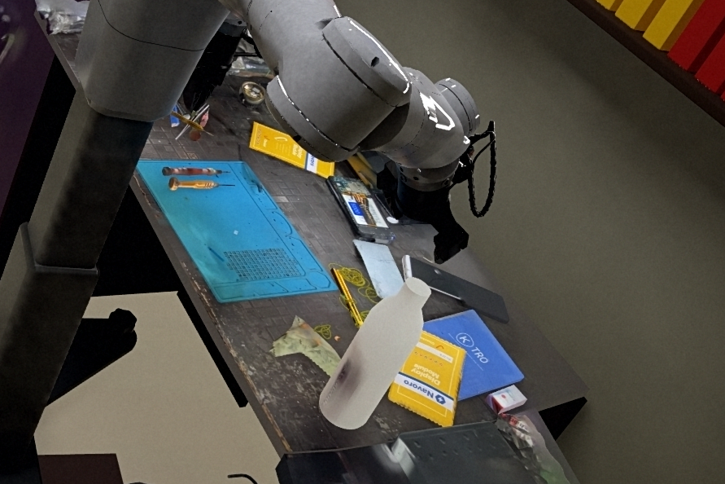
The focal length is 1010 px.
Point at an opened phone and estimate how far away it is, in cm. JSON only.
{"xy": [364, 204], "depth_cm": 180.0}
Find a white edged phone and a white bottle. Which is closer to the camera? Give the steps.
White edged phone: at (443, 280), depth ≈ 170.9 cm
White bottle: at (382, 352), depth ≈ 126.0 cm
Comparison: 126.0 < 170.9
Closer: white bottle
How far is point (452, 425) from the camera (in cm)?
141.0
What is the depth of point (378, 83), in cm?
89.2
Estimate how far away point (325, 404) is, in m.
1.329
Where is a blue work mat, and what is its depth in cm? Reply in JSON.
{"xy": [251, 265], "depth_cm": 154.4}
